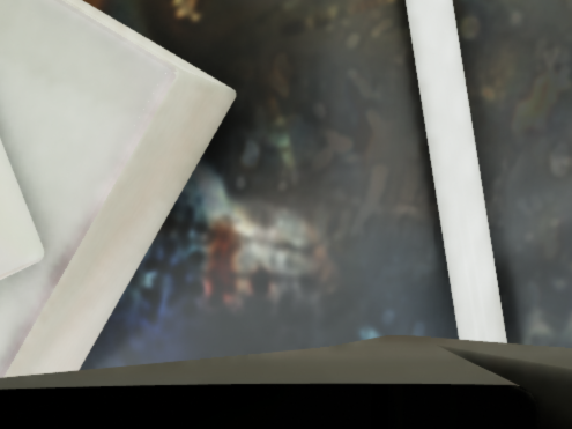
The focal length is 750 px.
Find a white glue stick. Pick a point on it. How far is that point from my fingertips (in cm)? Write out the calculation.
Where the fingertips would meet: at (398, 403), depth ≈ 7.2 cm
White glue stick: at (462, 178), depth ≈ 16.3 cm
Ahead = object depth - fingertip depth = 16.3 - 7.2 = 9.1 cm
Right of the fingertips ≈ 2.1 cm
Down from the fingertips ≈ -1.4 cm
Total distance = √(ahead² + right² + down²) = √(9.1² + 2.1² + (-1.4)²) = 9.4 cm
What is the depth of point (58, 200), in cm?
10.8
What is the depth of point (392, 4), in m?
0.175
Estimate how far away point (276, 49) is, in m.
0.175
